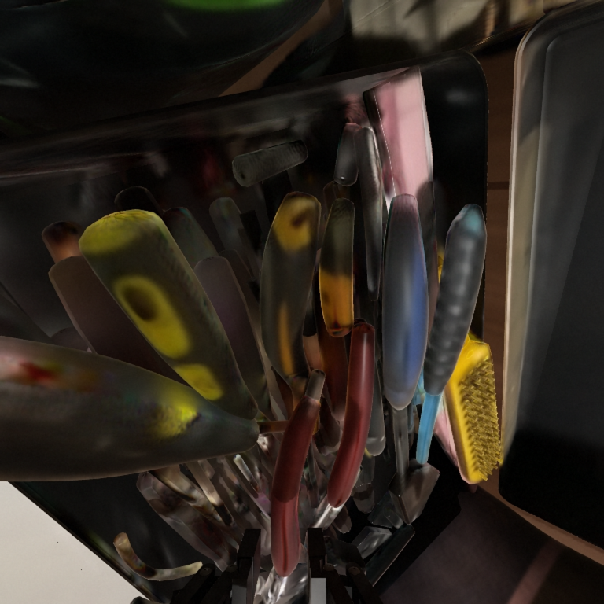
Question: how far away is the yellow spotted screwdriver at (181, 305) from the camera in this shot
Use a full sentence.
Answer: Seen from the camera, the yellow spotted screwdriver at (181, 305) lies at a depth of 8.1 centimetres.

Question: As seen in the photo, which lies farther from the camera: the dark grey-green screwdriver at (49, 408) or the yellow patched screwdriver at (278, 287)? Use a full sentence.
Answer: Of the dark grey-green screwdriver at (49, 408) and the yellow patched screwdriver at (278, 287), the one sitting further away is the yellow patched screwdriver.

Question: How much distance separates the camera from the point at (445, 336)? Use a full sentence.
Answer: The distance between the lens and the point at (445, 336) is 14.9 centimetres.

Question: Distance from camera to the yellow wire brush at (466, 408): does it exceed 10 centimetres? True or false?
Answer: true

Question: From the camera's point of view, how much farther is the point at (589, 173) than the point at (474, 96)? Use a full sentence.
Answer: The range offset of the point at (589, 173) beyond the point at (474, 96) is 2.5 centimetres.

Question: Would you say the point at (72, 113) or the point at (190, 221) is farther from the camera? Use a full sentence.
Answer: As for the point at (72, 113) and the point at (190, 221), the farther away is the point at (72, 113).

Question: i need the depth for the point at (154, 148)
Use a full sentence.
Answer: The estimated depth of the point at (154, 148) from the camera is 14.0 centimetres.

